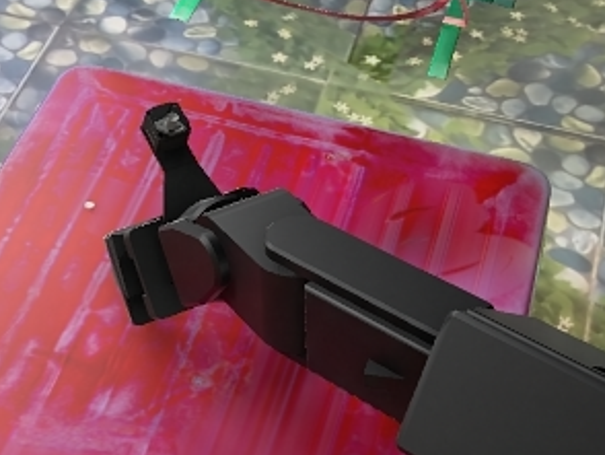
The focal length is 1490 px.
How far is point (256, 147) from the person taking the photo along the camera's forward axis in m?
1.23

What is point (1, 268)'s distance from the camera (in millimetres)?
1105

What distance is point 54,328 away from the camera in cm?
106.7

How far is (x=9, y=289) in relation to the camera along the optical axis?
1.09m

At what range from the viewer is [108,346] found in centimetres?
106.0

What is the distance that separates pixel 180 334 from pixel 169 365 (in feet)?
0.10

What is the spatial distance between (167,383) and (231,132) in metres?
0.28

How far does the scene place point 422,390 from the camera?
783 mm

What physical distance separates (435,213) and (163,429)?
30.5 centimetres

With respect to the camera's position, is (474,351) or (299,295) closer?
(474,351)

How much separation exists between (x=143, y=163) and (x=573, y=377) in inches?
21.53

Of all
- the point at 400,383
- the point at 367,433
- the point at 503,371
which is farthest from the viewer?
the point at 367,433

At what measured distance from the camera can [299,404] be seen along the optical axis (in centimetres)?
103.8

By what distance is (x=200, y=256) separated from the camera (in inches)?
36.87

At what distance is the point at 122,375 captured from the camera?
1.04 meters

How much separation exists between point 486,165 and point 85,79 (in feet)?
1.14

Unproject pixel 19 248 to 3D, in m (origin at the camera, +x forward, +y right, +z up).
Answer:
(1.122, -0.215, -0.016)

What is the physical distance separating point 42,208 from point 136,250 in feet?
0.58

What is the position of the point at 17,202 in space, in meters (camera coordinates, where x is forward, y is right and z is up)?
(1.157, -0.224, 0.019)

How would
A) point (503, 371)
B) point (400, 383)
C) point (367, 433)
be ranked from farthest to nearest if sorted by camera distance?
point (367, 433) > point (400, 383) > point (503, 371)

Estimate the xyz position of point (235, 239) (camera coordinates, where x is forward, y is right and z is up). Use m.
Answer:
(0.907, -0.041, -0.008)

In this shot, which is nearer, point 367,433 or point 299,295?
point 299,295

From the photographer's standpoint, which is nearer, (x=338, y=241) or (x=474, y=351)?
(x=474, y=351)
